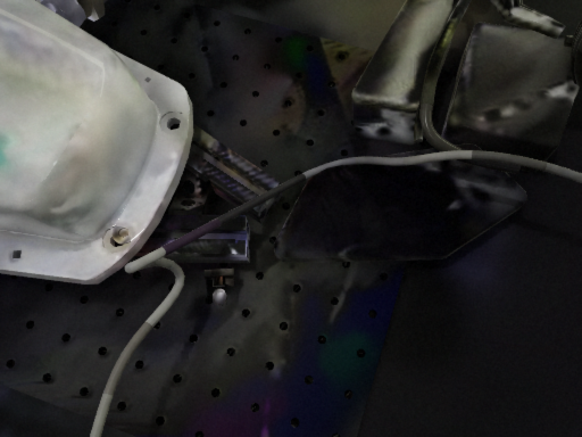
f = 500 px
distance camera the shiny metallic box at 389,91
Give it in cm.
32.0 centimeters
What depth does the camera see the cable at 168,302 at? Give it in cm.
27.1 centimeters
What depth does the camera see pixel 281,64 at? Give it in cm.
38.1 centimeters
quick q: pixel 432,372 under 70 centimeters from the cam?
yes
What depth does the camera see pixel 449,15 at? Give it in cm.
33.8 centimeters
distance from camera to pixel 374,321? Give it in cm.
31.7 centimeters
